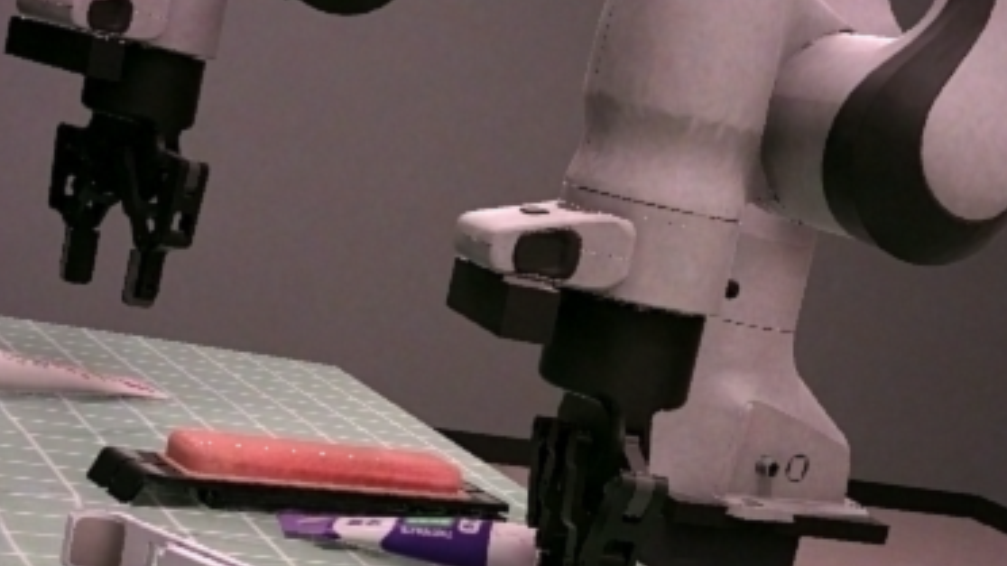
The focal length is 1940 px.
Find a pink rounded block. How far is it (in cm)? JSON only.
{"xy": [258, 453], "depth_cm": 116.6}
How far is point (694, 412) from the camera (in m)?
1.48
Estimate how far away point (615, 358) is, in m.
0.91
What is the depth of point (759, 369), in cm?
148.3
